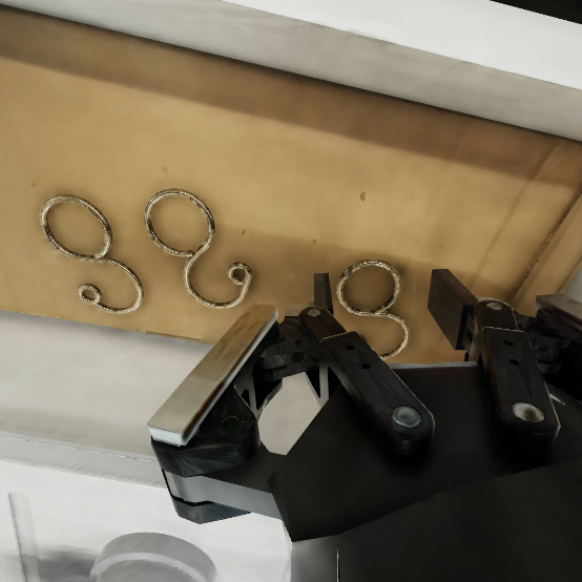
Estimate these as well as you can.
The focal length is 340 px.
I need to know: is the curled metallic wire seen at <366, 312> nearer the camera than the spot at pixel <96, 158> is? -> Nope.
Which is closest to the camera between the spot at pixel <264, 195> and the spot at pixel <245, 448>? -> The spot at pixel <245, 448>.
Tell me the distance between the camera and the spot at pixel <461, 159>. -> 153 mm.
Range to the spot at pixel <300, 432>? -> 174 mm.
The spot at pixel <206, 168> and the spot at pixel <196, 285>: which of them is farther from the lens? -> The spot at pixel <196, 285>.
